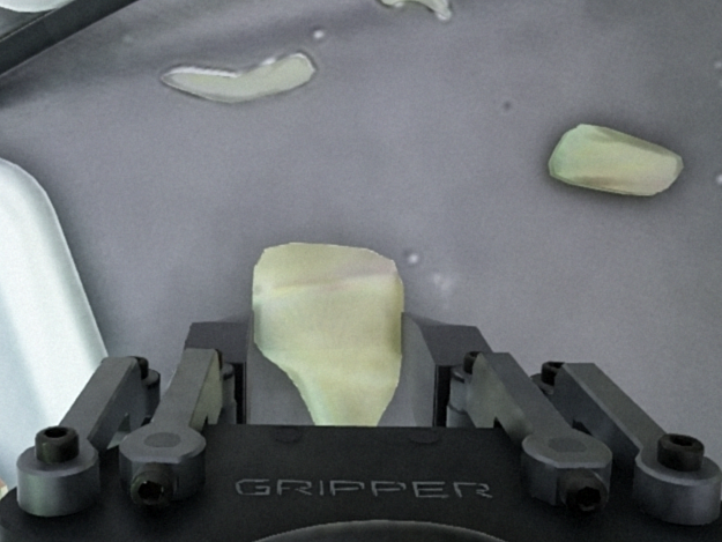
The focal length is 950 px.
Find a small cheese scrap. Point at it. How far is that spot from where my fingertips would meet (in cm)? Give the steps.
Where the fingertips would meet: pixel (326, 316), depth ≈ 23.5 cm
Small cheese scrap: pixel (567, 163), depth ≈ 27.5 cm
Forward = object depth − fingertip depth = 27.5 − 23.5 = 4.0 cm
Right of the fingertips ≈ 7.2 cm
Down from the fingertips ≈ -4.0 cm
Straight-line distance = √(forward² + right² + down²) = √(4.0² + 7.2² + (-4.0)²) = 9.2 cm
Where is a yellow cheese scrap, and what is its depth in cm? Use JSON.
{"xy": [348, 303], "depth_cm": 22.9}
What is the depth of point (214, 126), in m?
0.284
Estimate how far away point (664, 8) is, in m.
0.286
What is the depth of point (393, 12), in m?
0.287
